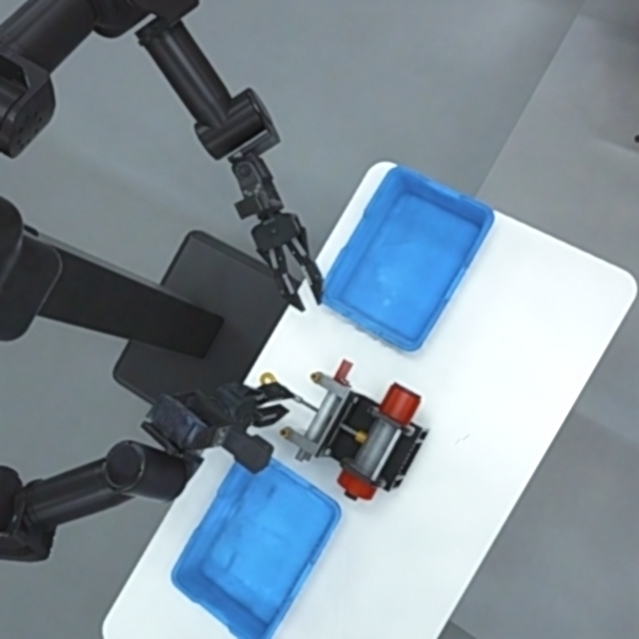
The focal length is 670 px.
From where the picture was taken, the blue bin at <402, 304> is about 1.37 m away.
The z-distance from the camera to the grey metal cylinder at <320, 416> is 1.19 m.
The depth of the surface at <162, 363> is 2.12 m.
